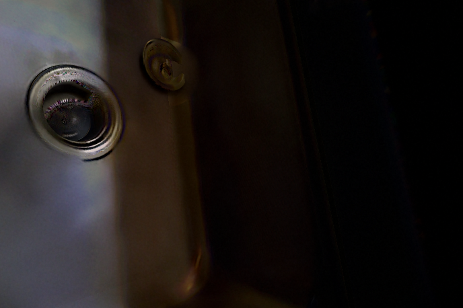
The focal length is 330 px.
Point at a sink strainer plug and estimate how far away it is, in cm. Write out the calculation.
Position in the image: (159, 65)
Edge pixels: (159, 38), (166, 90)
Span in pixels = sqrt((166 - 159)**2 + (90 - 38)**2) = 52 px
True span ~ 8.0 cm
Depth = focal length * true span / span in pixels = 330 * 8.0 / 52 = 50.8 cm
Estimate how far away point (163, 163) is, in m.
0.46
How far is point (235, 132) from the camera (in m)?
0.45
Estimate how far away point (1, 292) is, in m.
0.29
